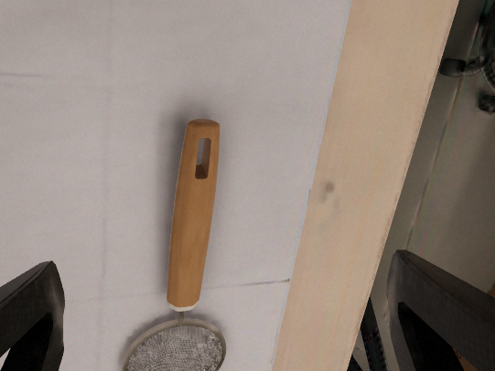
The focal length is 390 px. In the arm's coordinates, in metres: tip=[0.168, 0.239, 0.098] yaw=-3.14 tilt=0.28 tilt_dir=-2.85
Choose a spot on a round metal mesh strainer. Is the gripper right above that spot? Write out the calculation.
Round metal mesh strainer: at (191, 241)
Where the gripper would land: (157, 127)
Gap right in the picture ~ 0.011 m
Gap up in the picture ~ -0.063 m
Picture right, in the arm's axes = (cos(yaw), sin(yaw)) = (cos(-3.14), sin(-3.14)) = (-1.000, -0.002)
Picture up, in the arm's axes = (-sin(yaw), cos(yaw)) = (0.002, -1.000)
Move = gap right * picture right + gap up * picture up = 0.011 * (-1.000, -0.002) + (-0.063) * (0.002, -1.000) = (-0.011, 0.063) m
Goal = tip + move = (0.168, 0.239) + (-0.011, 0.063) = (0.157, 0.302) m
Distance to move = sqrt((-0.011)**2 + 0.063**2) = 0.064 m
Lined up (within 0.02 m)? 0.064 >= 0.02, so no
